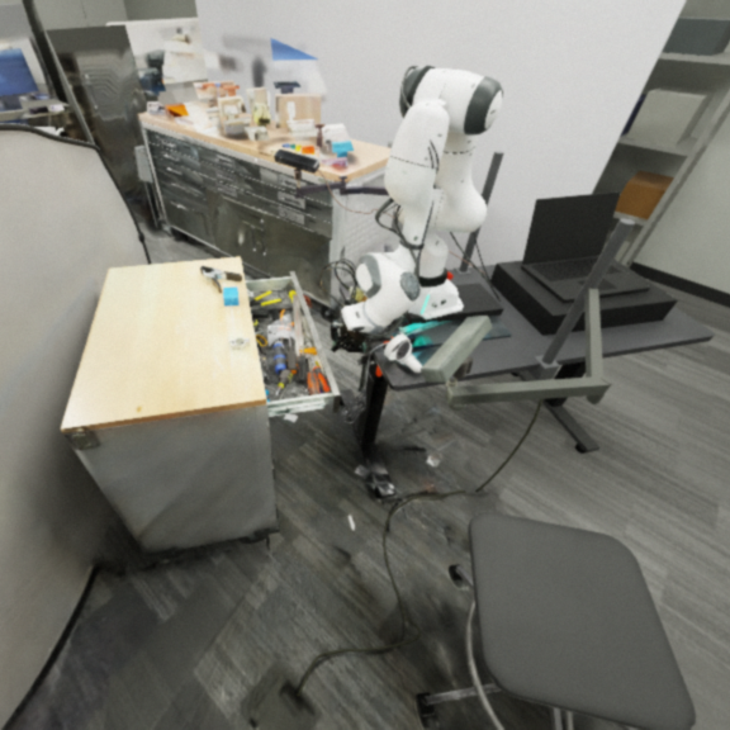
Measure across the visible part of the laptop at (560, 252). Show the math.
Actual span ~ 37.3 cm
Opposite edges: (548, 291), (578, 195)
Apparent span = sqrt((578 - 548)**2 + (291 - 195)**2) = 101 px
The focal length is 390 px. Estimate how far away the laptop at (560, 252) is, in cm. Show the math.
Depth = focal length * actual span / apparent span = 390 * 37.3 / 101 = 144.0 cm
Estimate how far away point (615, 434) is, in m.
1.961
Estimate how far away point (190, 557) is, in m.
1.511
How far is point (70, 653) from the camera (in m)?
1.289
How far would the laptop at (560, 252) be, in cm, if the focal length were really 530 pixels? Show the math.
Depth = focal length * actual span / apparent span = 530 * 37.3 / 101 = 195.7 cm
